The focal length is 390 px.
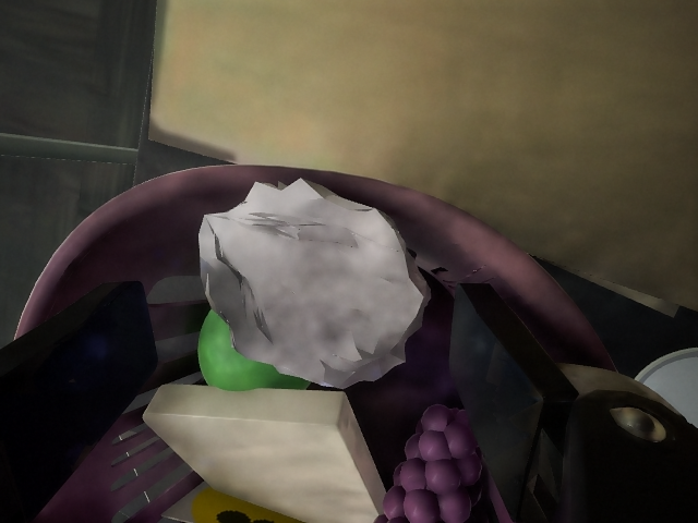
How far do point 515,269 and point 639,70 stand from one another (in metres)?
0.10

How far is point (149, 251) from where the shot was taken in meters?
0.11

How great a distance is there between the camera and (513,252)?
0.07 metres

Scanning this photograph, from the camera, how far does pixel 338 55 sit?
15.3 cm

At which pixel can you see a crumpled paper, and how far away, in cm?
(312, 276), 8.1 cm

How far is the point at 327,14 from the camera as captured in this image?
0.15m

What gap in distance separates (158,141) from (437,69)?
0.13m

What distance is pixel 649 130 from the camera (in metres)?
0.13

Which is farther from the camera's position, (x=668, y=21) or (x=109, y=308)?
(x=668, y=21)

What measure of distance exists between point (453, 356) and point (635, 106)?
0.360 ft

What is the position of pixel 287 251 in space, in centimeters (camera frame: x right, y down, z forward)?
(-1.2, -0.2, 7.9)

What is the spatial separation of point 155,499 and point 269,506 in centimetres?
4.8

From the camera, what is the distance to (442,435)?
14.3 centimetres

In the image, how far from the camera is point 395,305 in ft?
0.25

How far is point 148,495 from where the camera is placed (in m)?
0.16

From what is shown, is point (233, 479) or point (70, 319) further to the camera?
point (233, 479)

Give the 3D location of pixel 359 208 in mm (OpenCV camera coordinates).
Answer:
(2, -10, 72)

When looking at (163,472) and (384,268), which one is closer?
(384,268)
